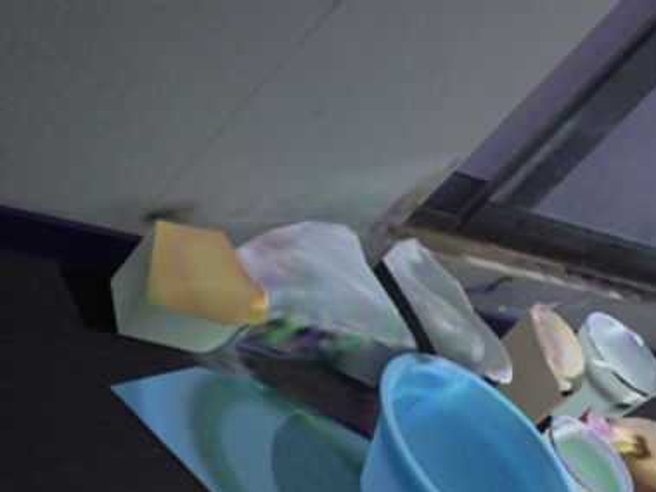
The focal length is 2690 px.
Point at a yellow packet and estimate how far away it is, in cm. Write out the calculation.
Location: (220, 302)
Edge pixels: (116, 275), (268, 302)
Apparent span = sqrt((268 - 116)**2 + (302 - 275)**2) = 154 px
Physical span ~ 17.1 cm
Distance = focal length * physical span / apparent span = 2690 * 17.1 / 154 = 298.7 cm
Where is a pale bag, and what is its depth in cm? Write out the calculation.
Location: (328, 314)
Edge pixels: (259, 342), (375, 278)
Apparent span = sqrt((375 - 259)**2 + (342 - 278)**2) = 132 px
Physical span ~ 15.5 cm
Distance = focal length * physical span / apparent span = 2690 * 15.5 / 132 = 315.9 cm
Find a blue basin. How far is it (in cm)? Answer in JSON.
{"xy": [475, 480], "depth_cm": 306.2}
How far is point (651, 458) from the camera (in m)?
3.313
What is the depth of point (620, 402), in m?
3.353
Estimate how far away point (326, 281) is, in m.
2.999
